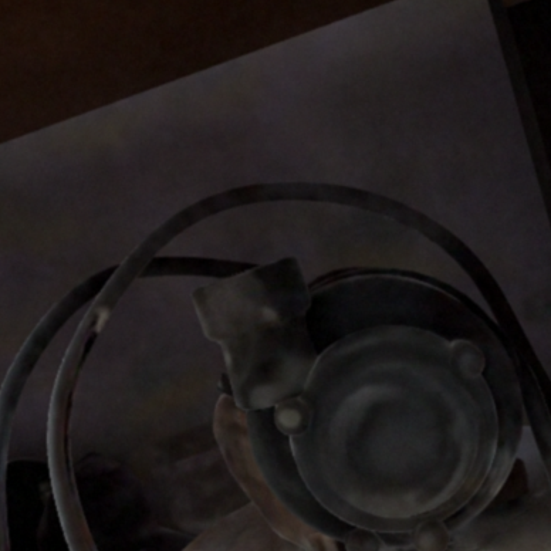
Question: Distance between the point at [247, 90] and the dark electric motor seen at [372, 440] please
Answer: 437 millimetres

Question: the depth at the dark electric motor seen at [372, 440]?
Answer: 330 millimetres

Question: Estimate the true distance between the point at [191, 154] and the point at [173, 70].
Answer: 81 millimetres

Question: Distance of the point at [247, 90] from the lens?
Answer: 689 millimetres

Question: What's the z-distance of the point at [191, 154] from the camera?
Answer: 697 millimetres

Question: How much larger is the depth of the point at [173, 70] than that of the point at [354, 328]?
Answer: 295 millimetres

Question: What is the depth value of the point at [548, 449]?
Answer: 341 millimetres

